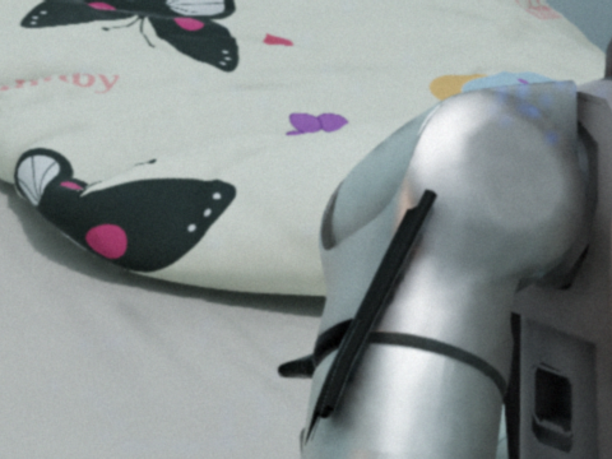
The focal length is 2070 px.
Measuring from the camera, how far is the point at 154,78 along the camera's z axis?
66.18 inches

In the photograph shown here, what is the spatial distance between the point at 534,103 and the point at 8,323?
763mm

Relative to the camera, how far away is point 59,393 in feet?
4.492

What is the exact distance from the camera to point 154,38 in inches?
68.80

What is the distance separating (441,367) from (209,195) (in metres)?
0.813

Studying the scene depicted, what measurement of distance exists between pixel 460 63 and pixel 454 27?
0.061 m

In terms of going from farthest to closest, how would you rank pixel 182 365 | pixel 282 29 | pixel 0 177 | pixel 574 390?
1. pixel 282 29
2. pixel 0 177
3. pixel 182 365
4. pixel 574 390

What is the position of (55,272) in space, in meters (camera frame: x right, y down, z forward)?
(-0.183, 0.031, 1.508)

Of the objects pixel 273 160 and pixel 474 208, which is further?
pixel 273 160

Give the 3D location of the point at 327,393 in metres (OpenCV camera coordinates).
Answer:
(0.007, 0.054, 0.682)

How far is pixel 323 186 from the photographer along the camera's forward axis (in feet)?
4.796

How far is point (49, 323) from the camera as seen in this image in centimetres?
144.6

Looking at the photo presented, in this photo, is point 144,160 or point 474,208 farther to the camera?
point 144,160

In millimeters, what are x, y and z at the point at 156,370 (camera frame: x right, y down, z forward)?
(-102, 96, 1404)

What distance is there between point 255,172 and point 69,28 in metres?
0.309

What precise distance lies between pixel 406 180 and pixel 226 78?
100.5 cm

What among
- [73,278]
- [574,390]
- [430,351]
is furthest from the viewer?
[73,278]

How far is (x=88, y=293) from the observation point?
148.5 centimetres

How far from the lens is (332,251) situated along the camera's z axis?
735 mm

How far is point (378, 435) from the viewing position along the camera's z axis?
672 millimetres

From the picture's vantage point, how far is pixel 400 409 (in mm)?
676

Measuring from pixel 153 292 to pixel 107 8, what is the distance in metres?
0.395

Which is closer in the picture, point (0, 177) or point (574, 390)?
point (574, 390)
